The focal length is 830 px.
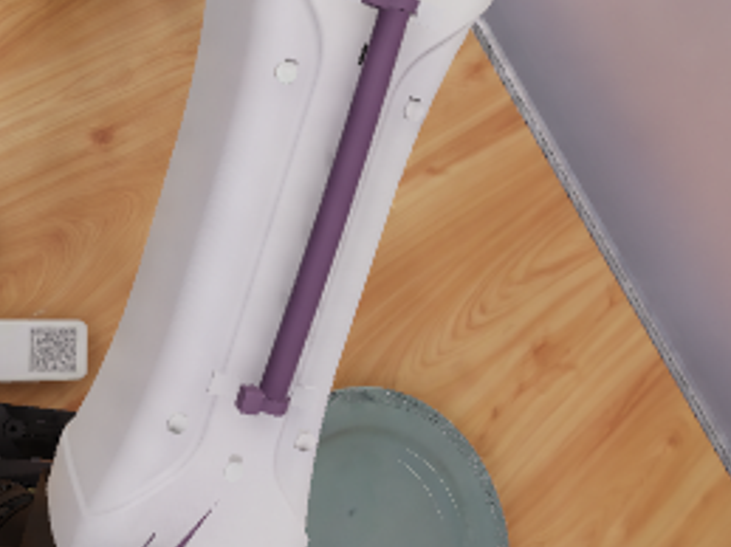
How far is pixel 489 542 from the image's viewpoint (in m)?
0.641

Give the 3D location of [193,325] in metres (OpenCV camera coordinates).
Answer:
(-0.042, 0.011, 0.191)

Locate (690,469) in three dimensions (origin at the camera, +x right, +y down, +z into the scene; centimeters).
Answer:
(25.2, 15.3, 78.5)

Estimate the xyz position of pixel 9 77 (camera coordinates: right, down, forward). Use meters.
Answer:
(-0.237, -0.130, 0.501)

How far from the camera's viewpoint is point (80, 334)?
490 mm

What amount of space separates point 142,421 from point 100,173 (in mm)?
371

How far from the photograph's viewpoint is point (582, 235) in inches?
29.97

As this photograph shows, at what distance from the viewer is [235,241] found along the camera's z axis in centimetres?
18.7

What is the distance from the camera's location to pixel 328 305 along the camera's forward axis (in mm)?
204

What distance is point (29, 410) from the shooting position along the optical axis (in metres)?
0.391

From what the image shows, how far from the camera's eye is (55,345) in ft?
1.576

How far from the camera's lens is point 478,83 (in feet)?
2.374

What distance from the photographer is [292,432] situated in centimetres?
21.1
